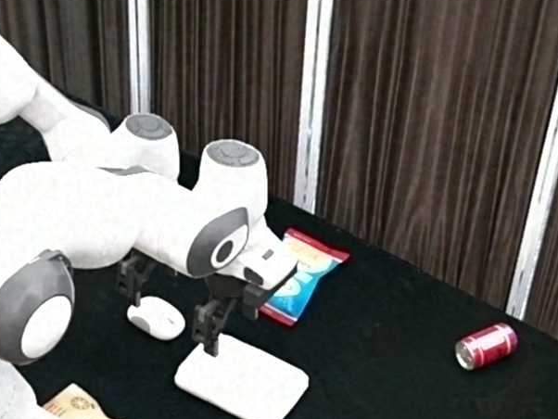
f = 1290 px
Operator: Estimate depth: the white flat pouch near <234, 387>.
Robot: 6.7 feet
Operator: Need the closer of the white computer mouse near <160, 325> and the spot at pixel <55, 302> to the camera.
Robot: The spot at pixel <55, 302>
Operator: If I'm looking through this camera, how far away is the red drink can near <486, 339>?
Robot: 6.9 feet
Operator: Is the separation between the spot at pixel <274, 412> and the camera under 3 feet? Answer yes or no.
Robot: No
Operator: What's the z-distance of the spot at pixel <225, 155> from the camera?
Robot: 5.3 feet
